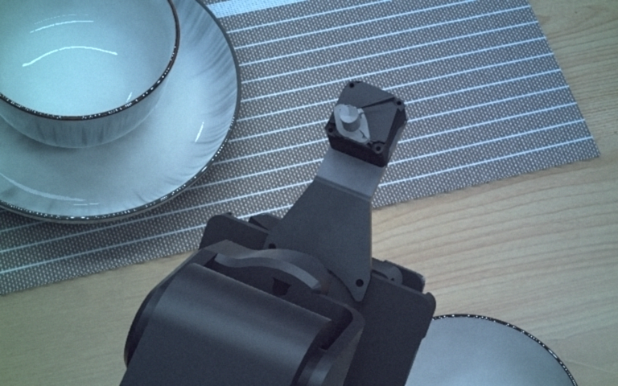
closer to camera: the spot at pixel [117, 207] or the spot at pixel [213, 307]? the spot at pixel [213, 307]
From the camera, how far is the spot at pixel [532, 115]? 1.014 m
What's the as-the-crow-flies distance from the spot at pixel [532, 115] to the spot at pixel [213, 307]? 0.444 m
Taking the spot at pixel [374, 285] as the closer one, how much farther is the spot at pixel [180, 53]? 0.307 m
distance from the spot at pixel [374, 285] to the spot at pixel [117, 207]? 0.281 m
